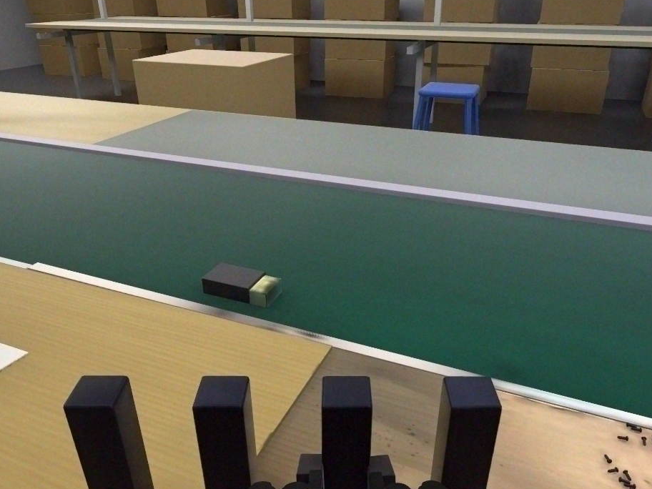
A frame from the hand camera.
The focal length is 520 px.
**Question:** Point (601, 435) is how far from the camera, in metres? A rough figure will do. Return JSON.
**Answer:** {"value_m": 0.35}

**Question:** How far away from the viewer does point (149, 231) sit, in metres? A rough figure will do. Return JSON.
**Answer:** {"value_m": 0.65}

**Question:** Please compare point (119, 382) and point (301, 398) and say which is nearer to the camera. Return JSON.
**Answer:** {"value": "point (119, 382)"}

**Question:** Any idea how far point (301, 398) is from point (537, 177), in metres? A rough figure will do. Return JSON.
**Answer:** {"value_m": 0.58}

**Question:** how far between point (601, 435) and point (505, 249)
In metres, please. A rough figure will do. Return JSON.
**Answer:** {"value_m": 0.28}

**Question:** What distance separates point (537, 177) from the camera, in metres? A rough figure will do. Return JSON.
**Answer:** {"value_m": 0.80}

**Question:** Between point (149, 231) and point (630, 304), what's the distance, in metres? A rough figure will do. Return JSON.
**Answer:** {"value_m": 0.54}

